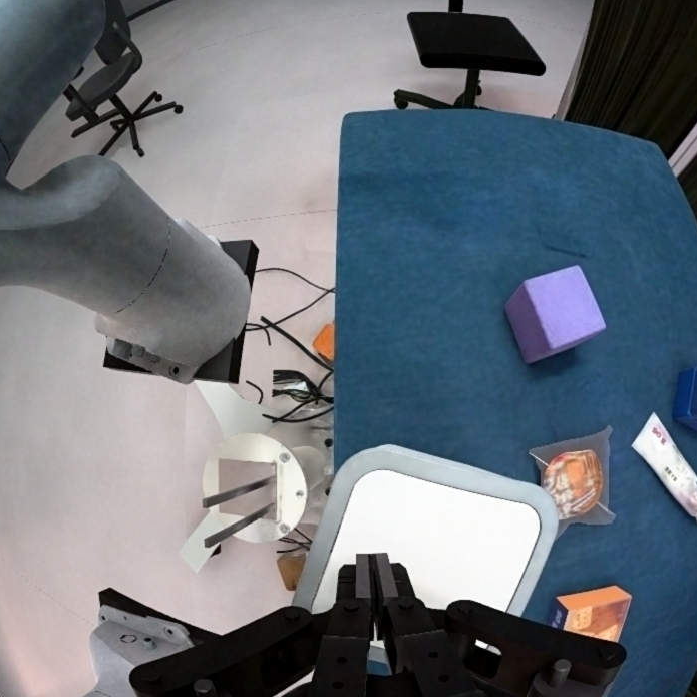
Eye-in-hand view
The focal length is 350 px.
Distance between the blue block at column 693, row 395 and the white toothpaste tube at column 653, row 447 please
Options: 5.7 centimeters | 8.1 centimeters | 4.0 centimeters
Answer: 8.1 centimeters
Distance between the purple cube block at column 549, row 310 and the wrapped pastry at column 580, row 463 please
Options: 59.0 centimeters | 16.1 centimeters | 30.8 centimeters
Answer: 16.1 centimeters
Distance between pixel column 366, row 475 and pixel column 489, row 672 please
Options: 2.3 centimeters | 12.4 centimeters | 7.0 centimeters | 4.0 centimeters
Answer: 12.4 centimeters
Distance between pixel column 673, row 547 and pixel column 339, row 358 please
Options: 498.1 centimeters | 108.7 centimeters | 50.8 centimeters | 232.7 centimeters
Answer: 50.8 centimeters
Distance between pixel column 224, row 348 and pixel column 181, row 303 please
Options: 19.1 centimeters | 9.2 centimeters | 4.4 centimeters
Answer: 9.2 centimeters
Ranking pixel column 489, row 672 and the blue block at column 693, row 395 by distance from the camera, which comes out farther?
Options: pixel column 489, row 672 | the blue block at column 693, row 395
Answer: the blue block at column 693, row 395
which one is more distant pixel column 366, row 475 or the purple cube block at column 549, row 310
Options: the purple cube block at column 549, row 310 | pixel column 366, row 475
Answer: the purple cube block at column 549, row 310
